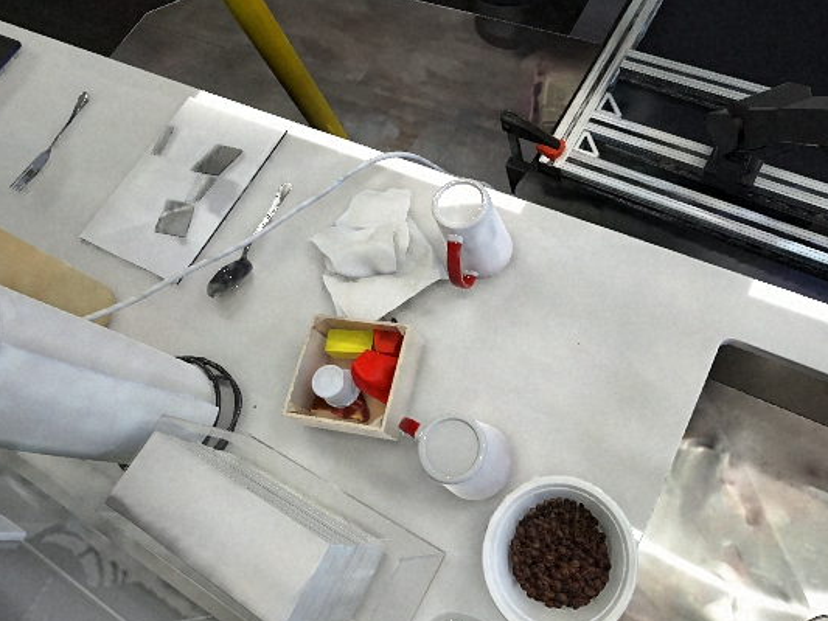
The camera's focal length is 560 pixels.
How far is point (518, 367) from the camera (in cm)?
70.2
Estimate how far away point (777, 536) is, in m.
0.740
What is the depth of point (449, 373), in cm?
71.4
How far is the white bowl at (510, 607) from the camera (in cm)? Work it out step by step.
Real size ≈ 15.5 cm
Edges: (481, 560), (638, 560)
Apparent size = 638 − 481 = 157 px
Depth = focal length × real size / apparent size = 560 × 15.5 / 157 = 55.3 cm
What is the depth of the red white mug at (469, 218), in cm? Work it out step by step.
Real size ≈ 13.4 cm
Edges: (459, 178), (484, 277)
Apparent size = √((484 − 459)² + (277 − 178)²) = 102 px
Depth = focal length × real size / apparent size = 560 × 13.4 / 102 = 73.6 cm
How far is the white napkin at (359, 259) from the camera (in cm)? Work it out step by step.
Real size ≈ 15.1 cm
Edges: (323, 277), (420, 232)
Apparent size = √((420 − 323)² + (277 − 232)²) = 107 px
Depth = focal length × real size / apparent size = 560 × 15.1 / 107 = 79.0 cm
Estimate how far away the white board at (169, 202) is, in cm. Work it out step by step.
Real size ≈ 29.9 cm
Edges: (128, 260), (236, 111)
Apparent size = √((236 − 128)² + (260 − 111)²) = 184 px
Depth = focal length × real size / apparent size = 560 × 29.9 / 184 = 91.0 cm
